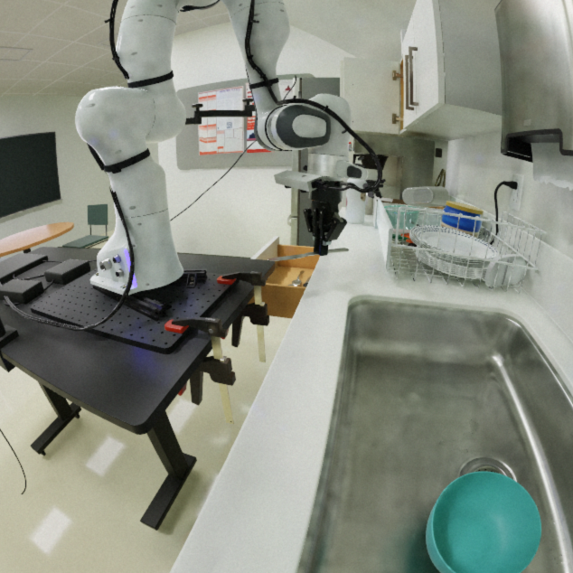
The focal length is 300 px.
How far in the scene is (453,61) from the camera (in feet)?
1.750

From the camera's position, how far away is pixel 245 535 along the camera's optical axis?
19.6cm

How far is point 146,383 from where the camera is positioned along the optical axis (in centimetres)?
36.9

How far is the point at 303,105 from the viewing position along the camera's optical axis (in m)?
0.491

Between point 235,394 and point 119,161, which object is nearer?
point 119,161

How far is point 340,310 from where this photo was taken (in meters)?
0.577

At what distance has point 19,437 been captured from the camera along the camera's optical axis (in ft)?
3.185

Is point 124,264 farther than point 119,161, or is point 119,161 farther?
point 124,264

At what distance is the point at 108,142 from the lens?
38.6cm

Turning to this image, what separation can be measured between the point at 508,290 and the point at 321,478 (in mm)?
718

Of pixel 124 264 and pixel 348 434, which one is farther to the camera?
pixel 124 264

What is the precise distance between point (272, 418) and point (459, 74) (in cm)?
88.8

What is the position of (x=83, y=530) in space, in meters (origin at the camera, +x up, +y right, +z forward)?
(-0.950, -0.787, 0.670)

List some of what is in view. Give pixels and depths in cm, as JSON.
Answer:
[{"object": "power brick", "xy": [19, 295], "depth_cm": 54.9}, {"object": "cabinet door", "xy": [428, 89], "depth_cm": 67.4}, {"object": "white dish rack", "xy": [389, 243], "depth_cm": 66.3}, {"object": "teal bowl", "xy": [510, 528], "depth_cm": 22.8}]

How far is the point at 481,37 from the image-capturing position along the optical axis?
1.550 ft

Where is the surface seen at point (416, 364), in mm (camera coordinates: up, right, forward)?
(-179, 296, 616)

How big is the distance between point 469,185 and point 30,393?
270.8cm

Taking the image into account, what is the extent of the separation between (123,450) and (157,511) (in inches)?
16.84
